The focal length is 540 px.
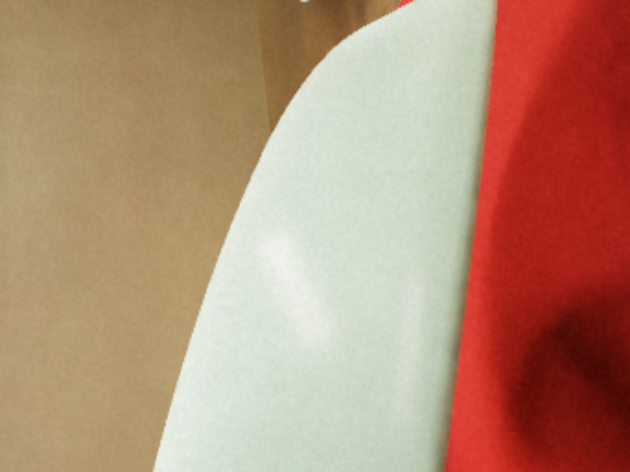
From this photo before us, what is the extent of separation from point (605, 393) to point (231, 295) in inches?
6.04

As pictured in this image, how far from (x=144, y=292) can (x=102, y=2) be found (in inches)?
12.76

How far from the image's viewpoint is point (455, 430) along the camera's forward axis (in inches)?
9.08

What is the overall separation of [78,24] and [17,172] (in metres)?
0.18

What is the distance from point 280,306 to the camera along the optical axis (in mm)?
38

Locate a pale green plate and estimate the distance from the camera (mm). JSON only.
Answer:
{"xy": [303, 336], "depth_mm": 35}

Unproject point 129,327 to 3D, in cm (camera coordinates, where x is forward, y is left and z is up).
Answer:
(46.3, 16.6, -8.2)

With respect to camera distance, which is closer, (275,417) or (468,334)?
(275,417)

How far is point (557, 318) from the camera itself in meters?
0.18

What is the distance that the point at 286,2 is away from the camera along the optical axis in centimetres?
51.6

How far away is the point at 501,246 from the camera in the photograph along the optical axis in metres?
0.21

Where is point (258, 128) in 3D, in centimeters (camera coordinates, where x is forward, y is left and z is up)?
(58.1, 6.1, 10.9)

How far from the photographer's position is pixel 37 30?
55.7cm

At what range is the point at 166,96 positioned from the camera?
22.31 inches

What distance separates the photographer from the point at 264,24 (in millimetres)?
605

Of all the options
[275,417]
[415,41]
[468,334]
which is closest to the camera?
[275,417]

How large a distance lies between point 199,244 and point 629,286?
40.8 cm

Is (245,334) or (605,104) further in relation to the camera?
(605,104)
